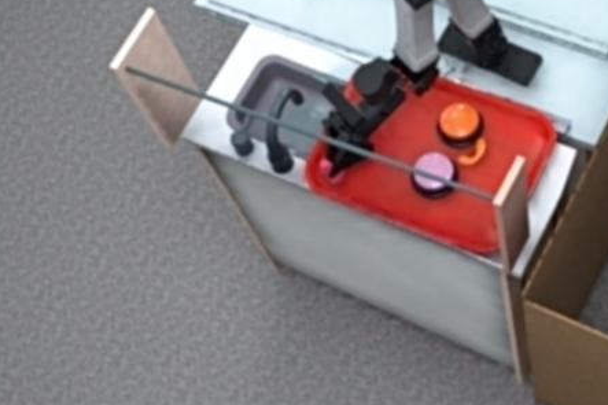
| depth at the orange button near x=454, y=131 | 2.11 m |
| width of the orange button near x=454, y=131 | 0.08 m |
